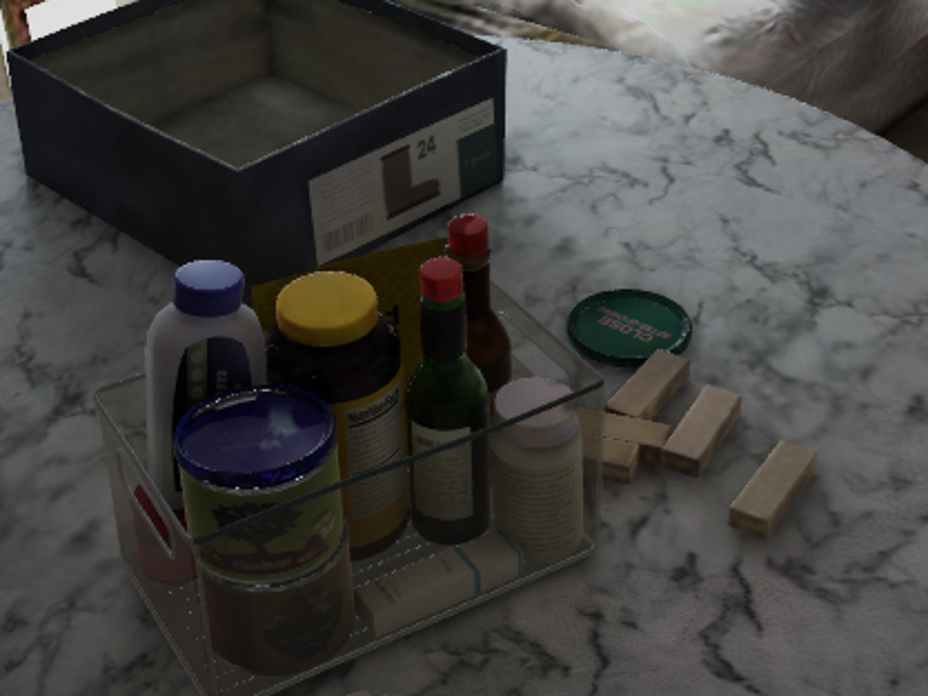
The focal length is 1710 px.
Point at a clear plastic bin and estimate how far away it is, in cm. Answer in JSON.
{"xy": [370, 543], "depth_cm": 90.0}
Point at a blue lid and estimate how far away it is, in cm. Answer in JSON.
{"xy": [277, 423], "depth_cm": 90.7}
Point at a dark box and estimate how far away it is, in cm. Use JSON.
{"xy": [341, 107], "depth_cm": 151.2}
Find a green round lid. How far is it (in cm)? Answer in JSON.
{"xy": [595, 325], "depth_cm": 119.6}
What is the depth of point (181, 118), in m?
1.509
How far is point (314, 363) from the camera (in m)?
0.934
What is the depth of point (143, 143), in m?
1.263
